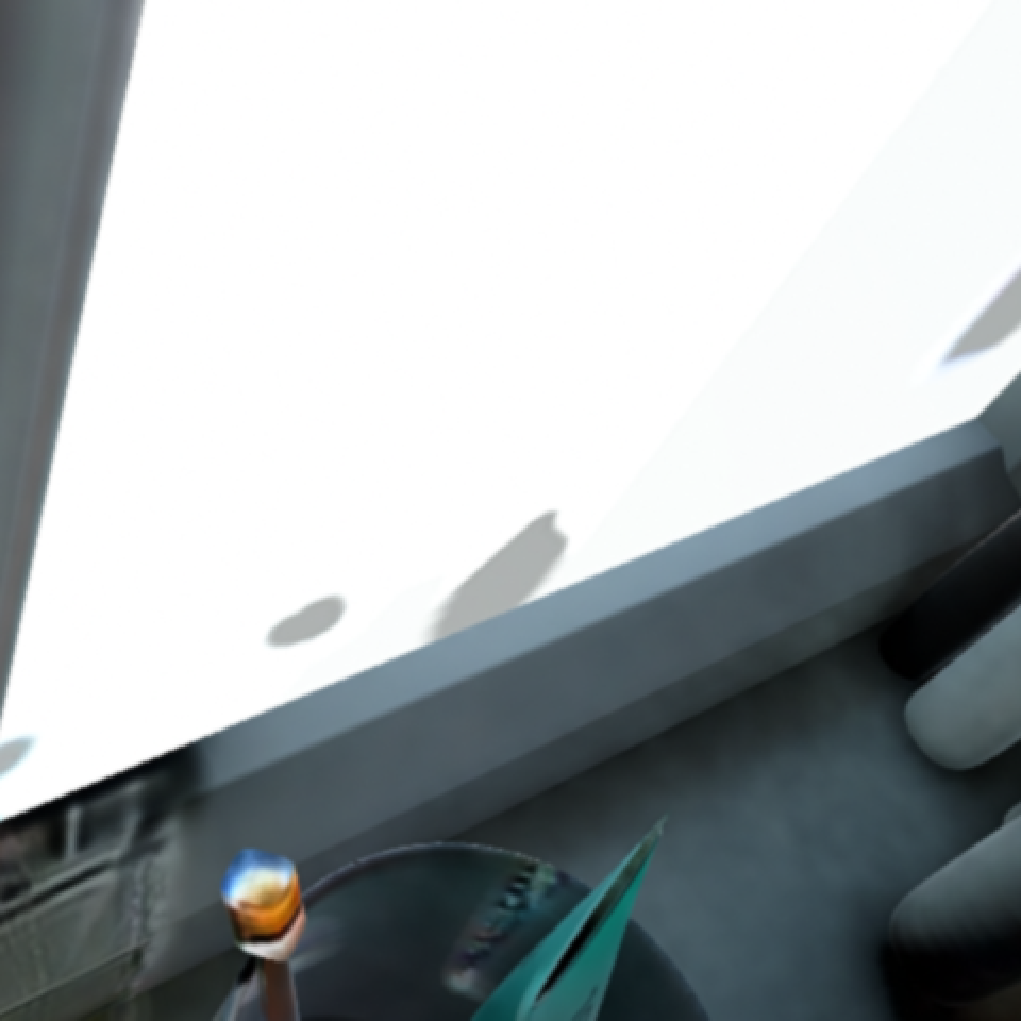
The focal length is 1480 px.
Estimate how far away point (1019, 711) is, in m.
0.525
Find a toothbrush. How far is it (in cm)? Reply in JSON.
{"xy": [273, 913], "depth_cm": 27.0}
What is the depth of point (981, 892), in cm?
46.6
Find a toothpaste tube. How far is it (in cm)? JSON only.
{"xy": [575, 971], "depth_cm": 28.5}
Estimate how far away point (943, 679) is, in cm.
55.1
